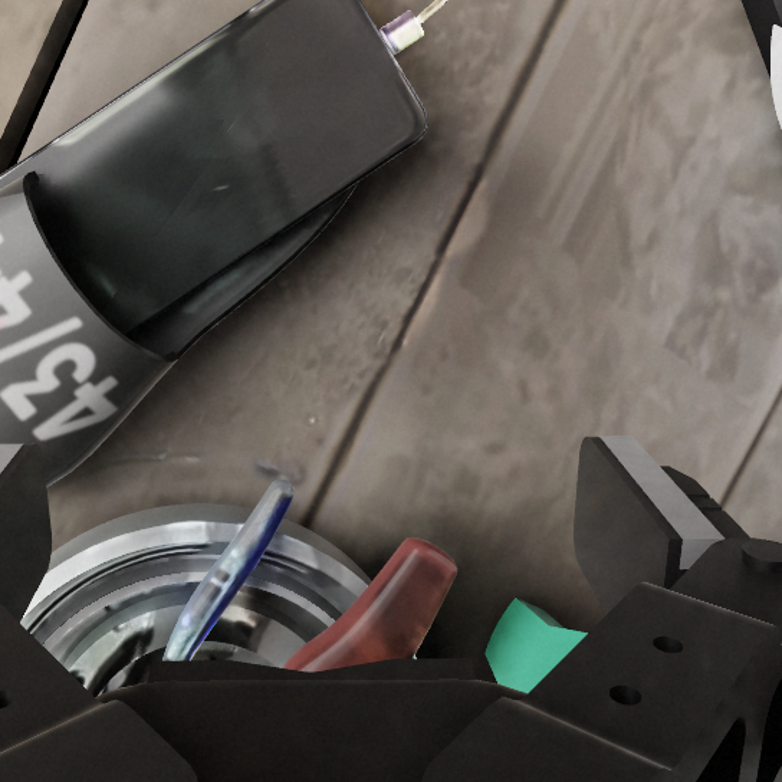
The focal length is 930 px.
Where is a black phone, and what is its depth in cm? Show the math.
Position in the image: (281, 117)
Edges: (157, 70), (270, 239)
Apparent size = √((270 - 157)² + (239 - 70)²) = 203 px
Actual size ≈ 7.1 cm
Distance from the camera = focal length × actual size / apparent size = 930 × 7.1 / 203 = 32.5 cm
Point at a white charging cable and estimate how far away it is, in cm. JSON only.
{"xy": [413, 30], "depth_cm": 33.5}
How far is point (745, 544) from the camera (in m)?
0.10
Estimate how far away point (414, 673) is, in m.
0.09
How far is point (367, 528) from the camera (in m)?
0.40
